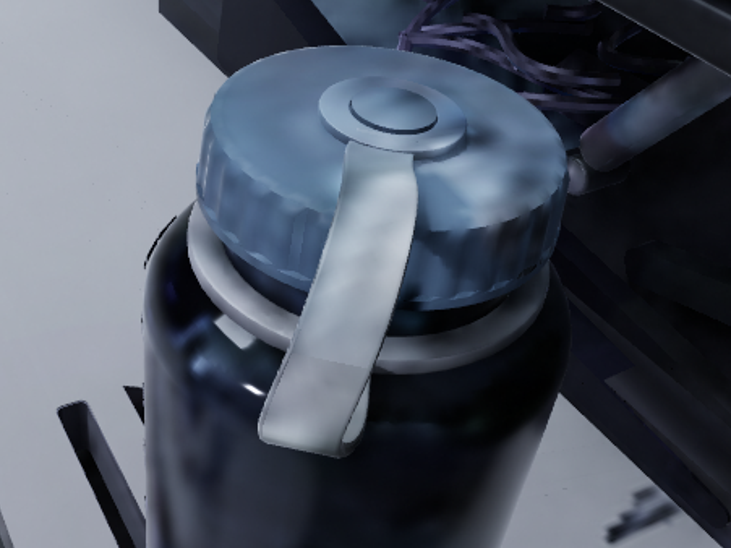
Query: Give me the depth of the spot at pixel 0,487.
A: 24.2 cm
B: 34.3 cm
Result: B: 34.3 cm
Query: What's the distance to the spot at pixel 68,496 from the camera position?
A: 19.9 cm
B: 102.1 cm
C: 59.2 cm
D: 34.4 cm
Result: D: 34.4 cm
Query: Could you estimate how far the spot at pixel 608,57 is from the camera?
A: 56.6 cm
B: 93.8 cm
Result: A: 56.6 cm
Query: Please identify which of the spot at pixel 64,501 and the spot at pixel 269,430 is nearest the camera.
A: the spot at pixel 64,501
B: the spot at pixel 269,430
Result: B: the spot at pixel 269,430
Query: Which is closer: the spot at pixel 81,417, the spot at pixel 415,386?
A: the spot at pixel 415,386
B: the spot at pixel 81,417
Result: A: the spot at pixel 415,386
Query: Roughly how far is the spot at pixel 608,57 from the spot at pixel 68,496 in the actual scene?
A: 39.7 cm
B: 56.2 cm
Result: A: 39.7 cm
